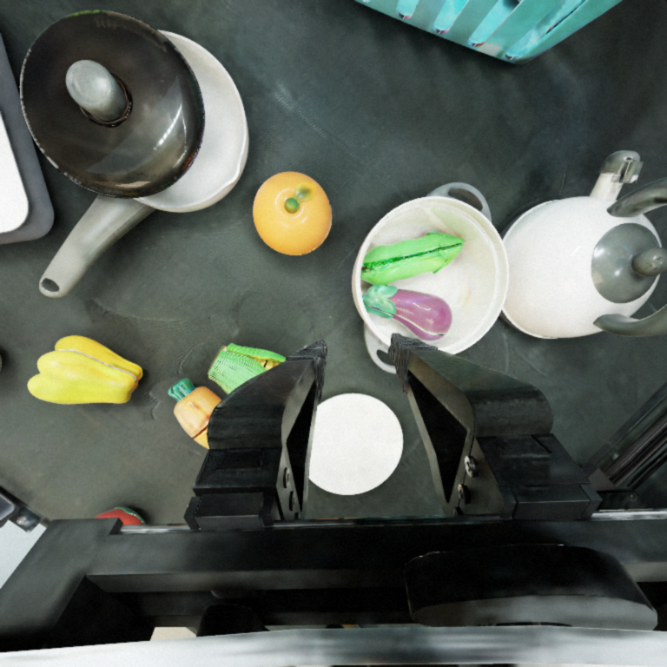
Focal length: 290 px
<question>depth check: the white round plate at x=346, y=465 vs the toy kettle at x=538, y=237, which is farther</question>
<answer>The white round plate</answer>
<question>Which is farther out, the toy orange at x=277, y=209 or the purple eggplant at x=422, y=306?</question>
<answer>The purple eggplant</answer>
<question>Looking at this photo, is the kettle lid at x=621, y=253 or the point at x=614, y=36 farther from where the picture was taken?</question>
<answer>The point at x=614, y=36</answer>
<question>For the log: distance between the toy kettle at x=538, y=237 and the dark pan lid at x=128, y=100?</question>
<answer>30.5cm</answer>
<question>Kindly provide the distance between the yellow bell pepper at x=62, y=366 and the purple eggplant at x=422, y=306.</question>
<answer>26.7cm</answer>
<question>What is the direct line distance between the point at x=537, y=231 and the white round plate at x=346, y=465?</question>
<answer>26.2cm</answer>
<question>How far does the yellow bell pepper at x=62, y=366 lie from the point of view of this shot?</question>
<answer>20.0cm</answer>
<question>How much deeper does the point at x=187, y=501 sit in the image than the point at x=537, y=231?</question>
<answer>4.2cm</answer>
